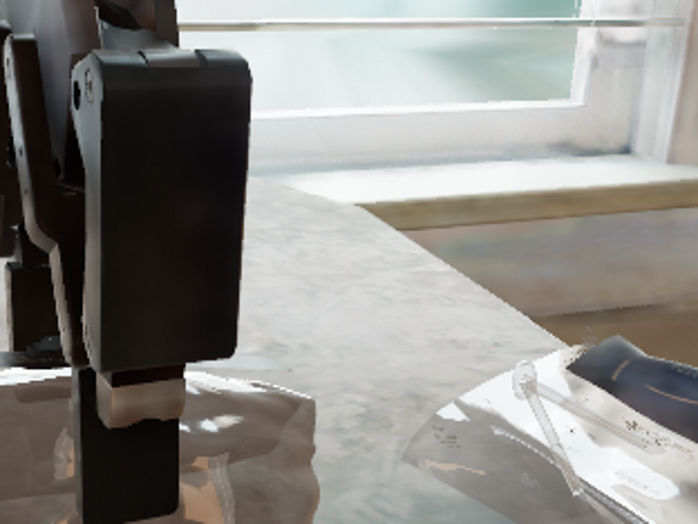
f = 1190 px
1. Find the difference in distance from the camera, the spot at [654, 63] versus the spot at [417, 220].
Relative to the camera, the spot at [654, 63] is deeper than the spot at [417, 220] by 14.2 cm.
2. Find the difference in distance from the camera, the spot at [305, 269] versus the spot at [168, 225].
Relative to the camera, the spot at [305, 269] is deeper than the spot at [168, 225] by 33.4 cm.
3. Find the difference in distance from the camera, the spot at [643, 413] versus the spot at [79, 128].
Relative to the camera, the spot at [643, 413] is deeper than the spot at [79, 128] by 7.5 cm.
